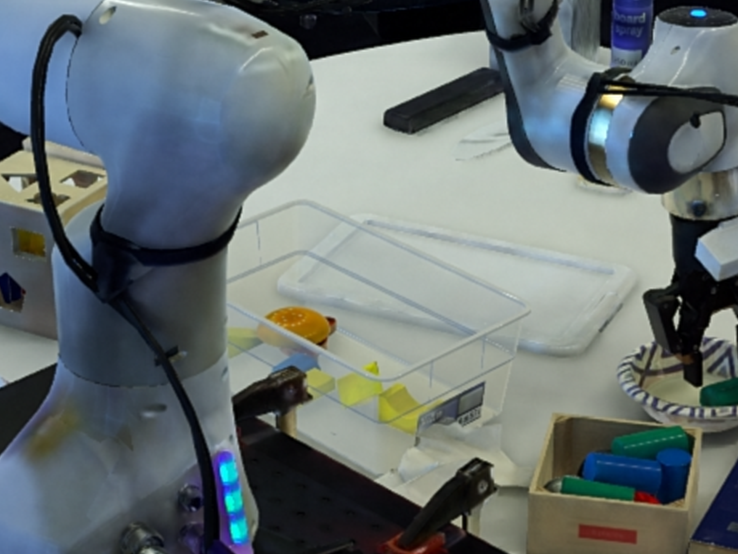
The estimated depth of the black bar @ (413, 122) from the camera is 8.2 feet.
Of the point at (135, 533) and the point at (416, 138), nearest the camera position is the point at (135, 533).
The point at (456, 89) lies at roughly 8.5 feet from the camera.
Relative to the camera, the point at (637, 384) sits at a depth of 6.3 feet.
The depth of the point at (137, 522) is 4.3 feet.
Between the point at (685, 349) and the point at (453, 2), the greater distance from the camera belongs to the point at (453, 2).
